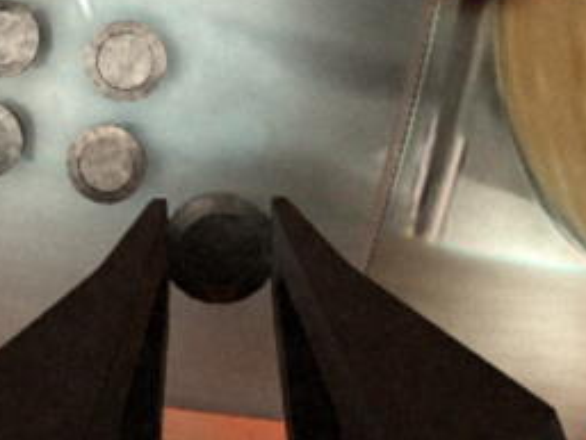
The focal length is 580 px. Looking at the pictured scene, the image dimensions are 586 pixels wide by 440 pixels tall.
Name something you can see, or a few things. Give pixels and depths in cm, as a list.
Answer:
- dark cap (222,267): 11.7 cm
- round cap (108,64): 15.3 cm

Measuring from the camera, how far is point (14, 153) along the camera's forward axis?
155 millimetres

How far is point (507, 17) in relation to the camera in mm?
165

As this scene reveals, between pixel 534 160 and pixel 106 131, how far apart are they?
0.436 ft

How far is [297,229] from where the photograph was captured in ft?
0.326

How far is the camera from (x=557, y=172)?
0.163m

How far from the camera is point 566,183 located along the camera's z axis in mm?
159

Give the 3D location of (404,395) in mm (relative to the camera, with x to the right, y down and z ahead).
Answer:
(12, 18, 57)

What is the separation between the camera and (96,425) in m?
0.052

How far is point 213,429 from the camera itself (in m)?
0.202

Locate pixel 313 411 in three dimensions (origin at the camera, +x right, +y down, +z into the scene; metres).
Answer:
(0.004, 0.035, 0.101)

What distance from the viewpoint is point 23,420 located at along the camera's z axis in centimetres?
4.9
